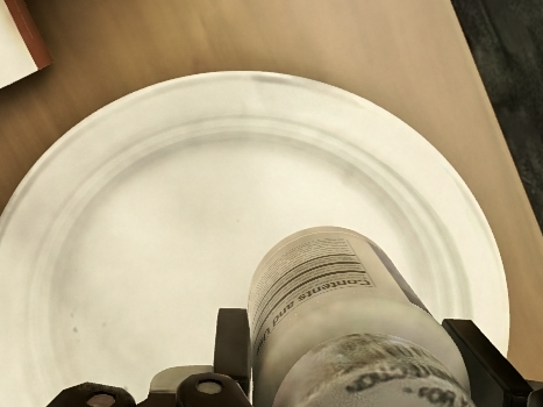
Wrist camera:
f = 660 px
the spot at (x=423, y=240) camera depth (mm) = 282
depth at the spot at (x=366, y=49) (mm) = 271
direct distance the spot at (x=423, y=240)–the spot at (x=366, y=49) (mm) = 83
